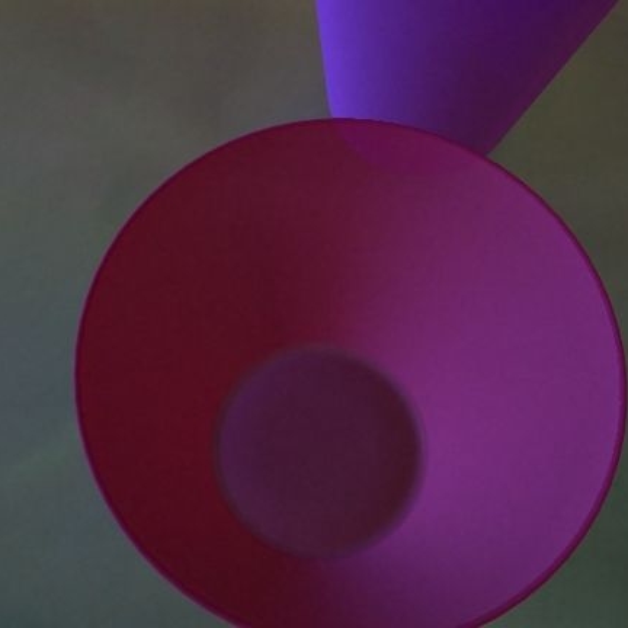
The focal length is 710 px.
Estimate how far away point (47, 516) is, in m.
0.17
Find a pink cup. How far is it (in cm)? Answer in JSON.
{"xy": [417, 419], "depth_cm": 17.8}
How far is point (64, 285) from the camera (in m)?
0.19
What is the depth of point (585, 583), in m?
0.17
